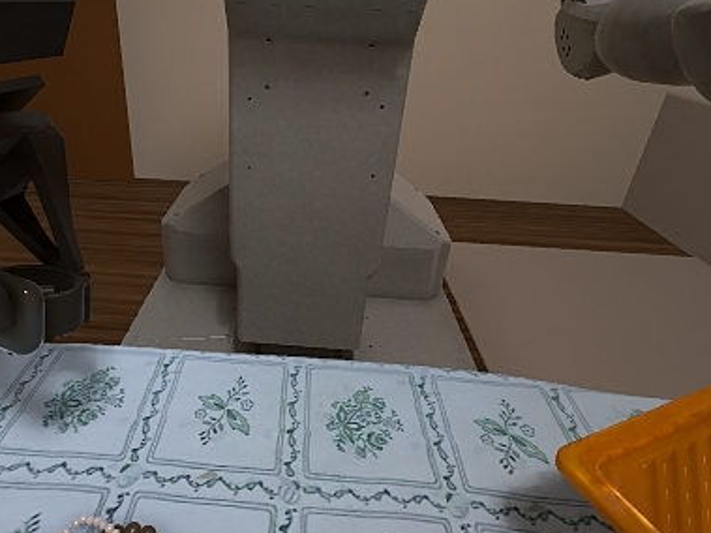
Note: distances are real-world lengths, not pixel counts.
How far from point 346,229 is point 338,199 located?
0.129 feet

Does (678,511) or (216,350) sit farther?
(216,350)

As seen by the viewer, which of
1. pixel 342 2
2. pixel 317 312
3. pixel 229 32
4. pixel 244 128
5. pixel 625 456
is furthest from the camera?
pixel 317 312

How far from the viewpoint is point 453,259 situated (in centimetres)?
144.5

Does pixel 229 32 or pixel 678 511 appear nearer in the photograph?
pixel 678 511

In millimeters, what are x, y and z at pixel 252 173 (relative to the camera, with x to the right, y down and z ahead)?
(-119, -105, 489)

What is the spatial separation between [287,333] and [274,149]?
25.1cm

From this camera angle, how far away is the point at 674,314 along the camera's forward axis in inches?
52.90

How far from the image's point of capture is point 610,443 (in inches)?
9.22

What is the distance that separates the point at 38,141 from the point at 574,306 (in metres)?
1.328

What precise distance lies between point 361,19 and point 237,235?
10.66 inches

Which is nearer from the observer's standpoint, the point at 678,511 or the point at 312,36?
the point at 678,511

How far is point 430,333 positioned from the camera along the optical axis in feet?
2.427

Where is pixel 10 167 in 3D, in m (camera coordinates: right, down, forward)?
(-0.175, -0.050, 0.204)

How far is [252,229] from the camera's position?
0.526 metres

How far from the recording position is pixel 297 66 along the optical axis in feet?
1.423

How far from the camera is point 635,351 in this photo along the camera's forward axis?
46.62 inches

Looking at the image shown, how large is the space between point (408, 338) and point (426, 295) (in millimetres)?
110

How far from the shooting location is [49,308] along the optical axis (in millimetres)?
198

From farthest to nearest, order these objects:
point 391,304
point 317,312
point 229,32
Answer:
1. point 391,304
2. point 317,312
3. point 229,32

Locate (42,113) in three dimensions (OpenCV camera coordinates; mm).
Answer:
(-159, -77, 203)

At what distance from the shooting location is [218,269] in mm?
744

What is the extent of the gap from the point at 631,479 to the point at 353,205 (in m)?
0.351
